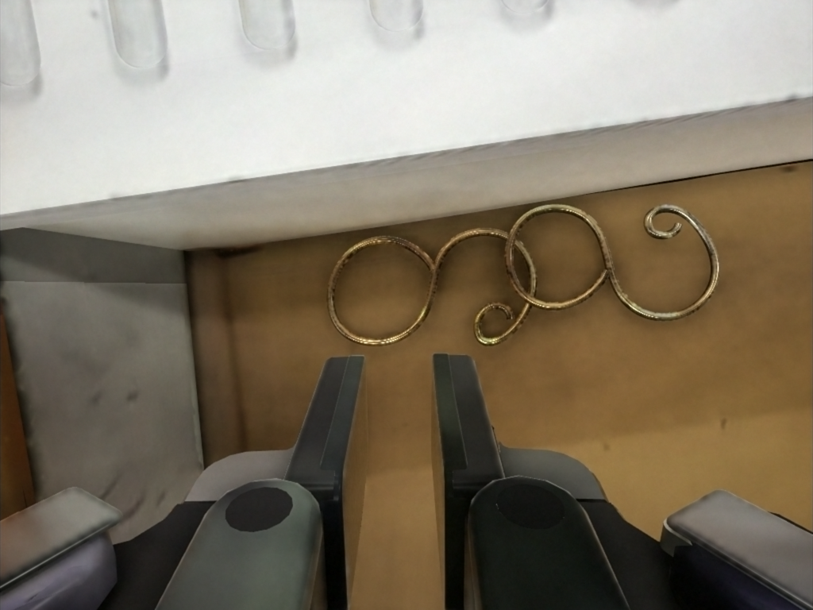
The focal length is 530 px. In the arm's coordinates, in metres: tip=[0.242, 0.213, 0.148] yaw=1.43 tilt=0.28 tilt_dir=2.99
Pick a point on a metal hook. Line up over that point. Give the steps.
Metal hook: at (441, 258)
Spot straight below the gripper: (401, 356)
Gap right in the picture ≈ 0.012 m
Gap up in the picture ≈ 0.033 m
Picture right, in the arm's axes = (cos(yaw), sin(yaw)) = (cos(1.43), sin(1.43)) = (0.140, 0.990)
Picture up, in the arm's axes = (-sin(yaw), cos(yaw)) = (-0.990, 0.140)
Move = gap right × picture right + gap up × picture up = 0.012 × (0.140, 0.990) + 0.033 × (-0.990, 0.140) = (-0.031, 0.017) m
Goal = tip + move = (0.242, 0.213) + (-0.031, 0.017) = (0.211, 0.230) m
Length of the move = √((-0.031)² + 0.017²) = 0.035 m
Lined up already (within 0.02 m)? 0.035 ≥ 0.02, so no
